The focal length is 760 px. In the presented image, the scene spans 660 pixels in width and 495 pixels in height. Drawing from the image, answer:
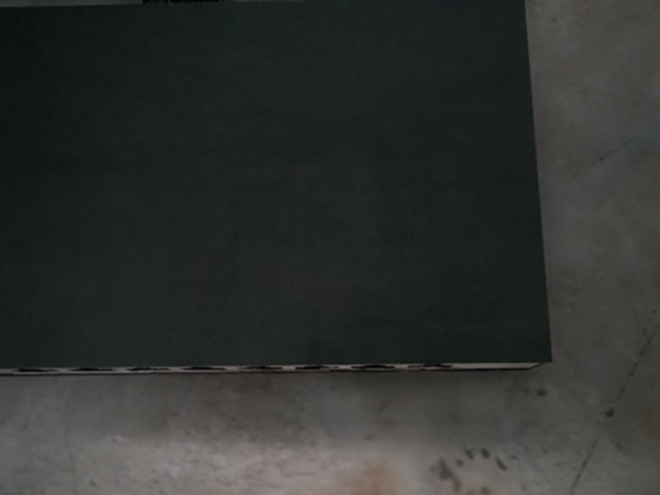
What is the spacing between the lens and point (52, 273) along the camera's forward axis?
0.193 m

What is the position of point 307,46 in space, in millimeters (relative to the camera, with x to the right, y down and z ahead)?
(-6, -54, 206)

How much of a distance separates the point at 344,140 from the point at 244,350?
0.197ft

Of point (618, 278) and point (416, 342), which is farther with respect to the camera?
point (618, 278)

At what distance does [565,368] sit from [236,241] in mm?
97

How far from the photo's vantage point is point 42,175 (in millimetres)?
199

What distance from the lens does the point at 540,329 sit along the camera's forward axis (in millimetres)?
186

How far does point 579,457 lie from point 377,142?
0.330ft

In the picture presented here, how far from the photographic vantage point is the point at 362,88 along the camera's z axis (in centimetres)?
20.3

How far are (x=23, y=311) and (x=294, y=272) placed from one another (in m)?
0.069

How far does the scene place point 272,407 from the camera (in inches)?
8.28

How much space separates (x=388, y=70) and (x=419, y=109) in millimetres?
14

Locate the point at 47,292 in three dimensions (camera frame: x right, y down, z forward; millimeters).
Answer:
(-71, 11, 192)

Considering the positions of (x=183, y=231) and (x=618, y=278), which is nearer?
(x=183, y=231)

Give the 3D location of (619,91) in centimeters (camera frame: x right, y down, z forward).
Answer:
(8.7, -4.7, 23.0)

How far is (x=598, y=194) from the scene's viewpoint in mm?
222

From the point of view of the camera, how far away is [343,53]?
205 mm

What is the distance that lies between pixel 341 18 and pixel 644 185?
0.100 meters

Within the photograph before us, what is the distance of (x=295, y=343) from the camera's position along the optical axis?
187mm

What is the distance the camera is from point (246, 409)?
0.690 ft

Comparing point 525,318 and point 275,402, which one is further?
point 275,402
